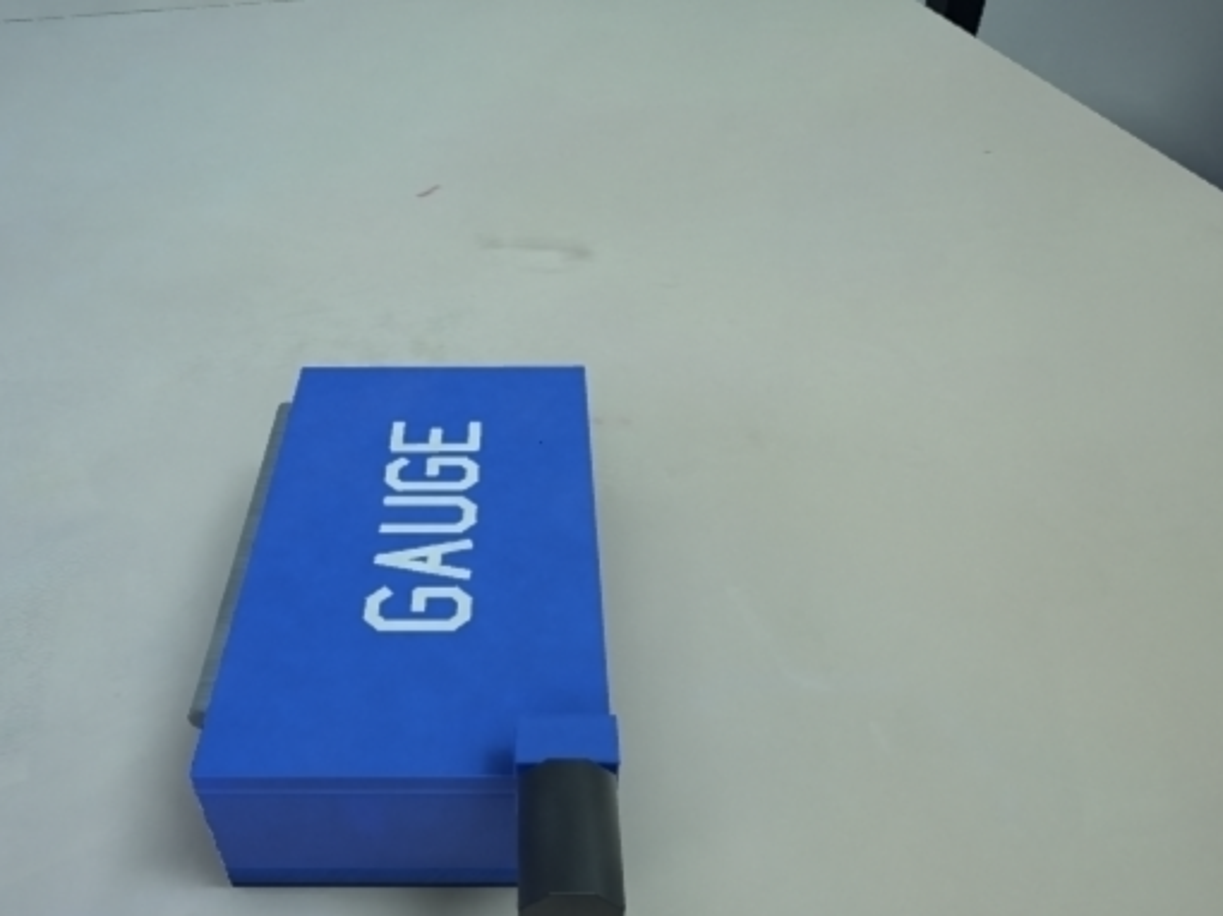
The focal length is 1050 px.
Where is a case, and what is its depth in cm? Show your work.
Pixel: (406, 641)
Opposite edges: (203, 659), (606, 655)
Size in the image = √((606 - 203)² + (659 - 655)²) = 403 px
Physical size ≈ 6.3 cm
Depth = focal length × physical size / size in the image = 1050 × 6.3 / 403 = 16.4 cm
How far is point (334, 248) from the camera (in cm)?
32.6
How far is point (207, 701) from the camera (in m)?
0.16
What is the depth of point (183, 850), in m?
0.17
